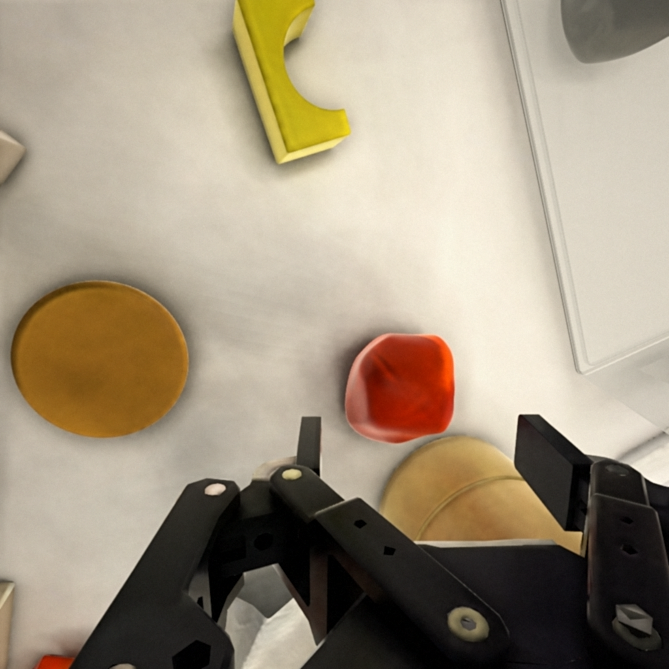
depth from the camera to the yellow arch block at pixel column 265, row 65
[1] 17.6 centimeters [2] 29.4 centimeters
1
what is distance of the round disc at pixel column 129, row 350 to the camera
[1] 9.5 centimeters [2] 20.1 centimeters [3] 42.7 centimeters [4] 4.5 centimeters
2
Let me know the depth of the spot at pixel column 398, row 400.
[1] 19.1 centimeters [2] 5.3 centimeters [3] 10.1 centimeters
1
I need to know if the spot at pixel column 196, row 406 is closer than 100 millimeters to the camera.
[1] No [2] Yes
1
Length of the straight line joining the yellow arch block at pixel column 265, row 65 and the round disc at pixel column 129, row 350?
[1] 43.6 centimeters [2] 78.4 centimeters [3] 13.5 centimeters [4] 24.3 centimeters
3
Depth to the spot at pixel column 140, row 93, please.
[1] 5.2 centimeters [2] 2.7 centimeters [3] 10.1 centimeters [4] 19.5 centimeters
4
